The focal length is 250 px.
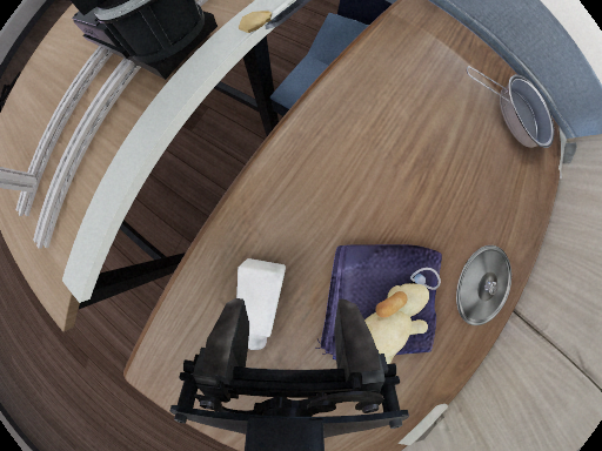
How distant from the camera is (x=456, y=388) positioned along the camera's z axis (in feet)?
0.698

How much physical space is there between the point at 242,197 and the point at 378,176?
0.120 meters

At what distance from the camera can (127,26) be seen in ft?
0.406

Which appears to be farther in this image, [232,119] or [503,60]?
[232,119]

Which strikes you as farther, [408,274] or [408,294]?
[408,274]

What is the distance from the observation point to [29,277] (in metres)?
0.207

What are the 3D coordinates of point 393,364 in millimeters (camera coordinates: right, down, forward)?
(42, 64, 95)

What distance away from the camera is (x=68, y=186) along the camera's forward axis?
20.9 cm

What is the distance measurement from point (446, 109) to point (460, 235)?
13.4 cm

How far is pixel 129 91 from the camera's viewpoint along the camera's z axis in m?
0.214

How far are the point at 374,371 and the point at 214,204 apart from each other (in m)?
0.880

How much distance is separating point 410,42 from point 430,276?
0.261 m

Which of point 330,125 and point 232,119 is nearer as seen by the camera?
point 330,125

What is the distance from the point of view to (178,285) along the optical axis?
0.205m

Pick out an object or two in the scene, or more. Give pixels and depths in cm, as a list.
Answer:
- silver pot lid [482,294]: 20.9 cm

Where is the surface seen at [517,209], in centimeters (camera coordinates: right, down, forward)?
(26.1, -1.9, 21.6)

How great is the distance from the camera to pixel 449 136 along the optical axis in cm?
21.3

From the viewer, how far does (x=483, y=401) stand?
173 millimetres
